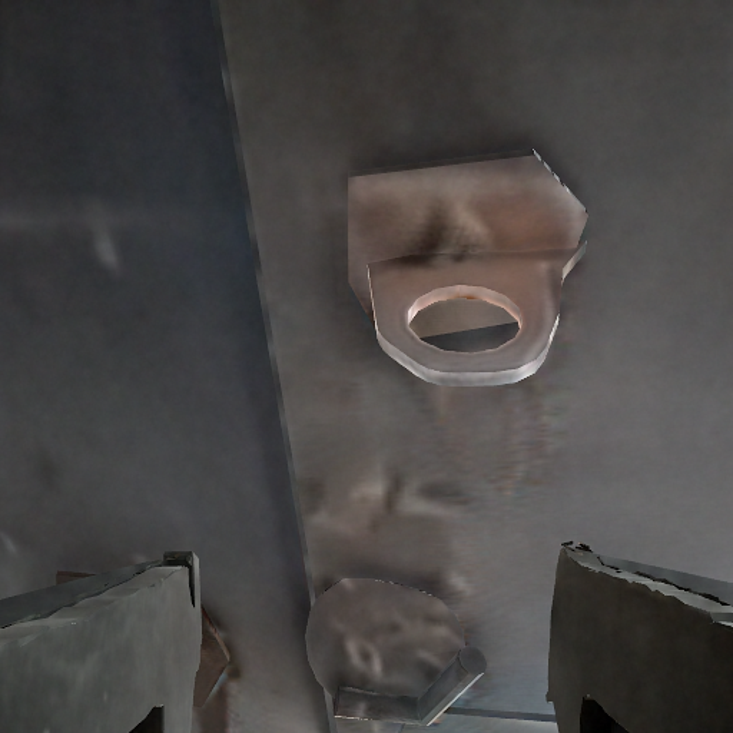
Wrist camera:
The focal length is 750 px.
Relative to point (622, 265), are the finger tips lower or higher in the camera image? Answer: Lower.
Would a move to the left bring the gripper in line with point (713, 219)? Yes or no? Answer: No.
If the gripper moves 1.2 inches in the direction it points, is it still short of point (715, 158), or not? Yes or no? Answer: No.
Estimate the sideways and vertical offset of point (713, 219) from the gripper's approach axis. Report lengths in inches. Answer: Right 1.3 inches, up 1.4 inches.
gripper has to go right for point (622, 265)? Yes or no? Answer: Yes.
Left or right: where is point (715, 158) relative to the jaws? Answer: Right.
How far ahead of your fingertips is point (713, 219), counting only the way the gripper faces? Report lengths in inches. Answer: 0.6 inches.
